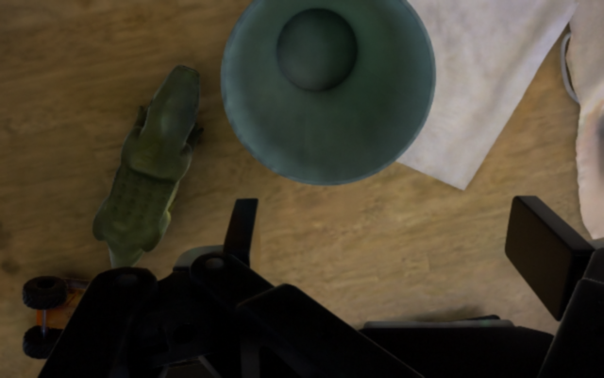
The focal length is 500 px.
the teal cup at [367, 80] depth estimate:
29.3 centimetres
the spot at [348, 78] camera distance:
32.4 centimetres
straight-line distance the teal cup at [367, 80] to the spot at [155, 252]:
20.0 centimetres
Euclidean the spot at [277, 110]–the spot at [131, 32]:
11.5 centimetres
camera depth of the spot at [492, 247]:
39.3 centimetres
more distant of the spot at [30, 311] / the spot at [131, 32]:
the spot at [30, 311]
